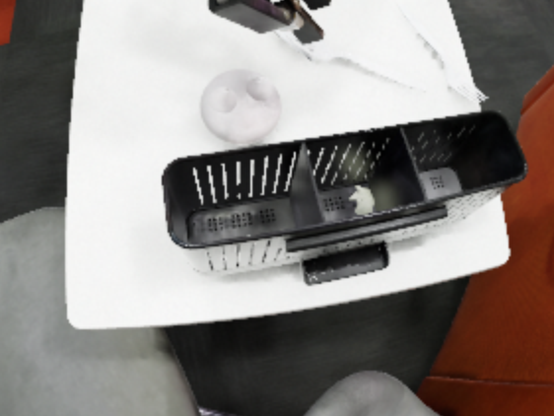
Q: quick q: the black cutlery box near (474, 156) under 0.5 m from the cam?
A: Yes
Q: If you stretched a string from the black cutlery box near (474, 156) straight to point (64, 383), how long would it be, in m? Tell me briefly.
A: distance from the black cutlery box near (474, 156) to point (64, 383) is roughly 0.594 m
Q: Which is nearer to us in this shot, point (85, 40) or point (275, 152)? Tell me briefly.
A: Of point (85, 40) and point (275, 152), nearest the camera position is point (275, 152).
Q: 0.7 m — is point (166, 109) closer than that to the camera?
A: Yes
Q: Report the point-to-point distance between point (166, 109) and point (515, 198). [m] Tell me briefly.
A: The direct distance between point (166, 109) and point (515, 198) works out to 0.756 m.
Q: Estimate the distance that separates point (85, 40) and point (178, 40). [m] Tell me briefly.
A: Straight-line distance, point (85, 40) to point (178, 40): 0.107 m.
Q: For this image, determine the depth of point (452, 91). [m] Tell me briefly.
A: Measured from the camera, point (452, 91) is 0.446 m away.
